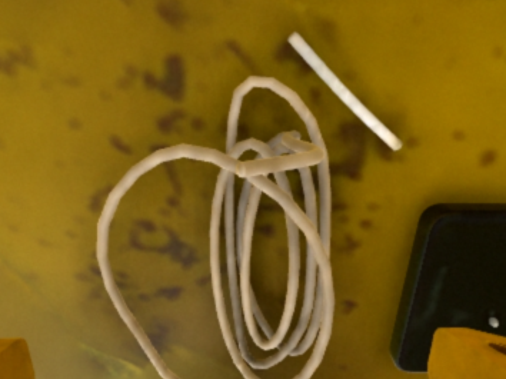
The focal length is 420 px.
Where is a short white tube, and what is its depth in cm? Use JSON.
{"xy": [326, 76], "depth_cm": 12.2}
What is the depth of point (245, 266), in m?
0.135
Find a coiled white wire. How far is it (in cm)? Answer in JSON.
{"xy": [315, 149], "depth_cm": 9.0}
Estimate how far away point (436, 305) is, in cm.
14.7
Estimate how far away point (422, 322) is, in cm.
15.0
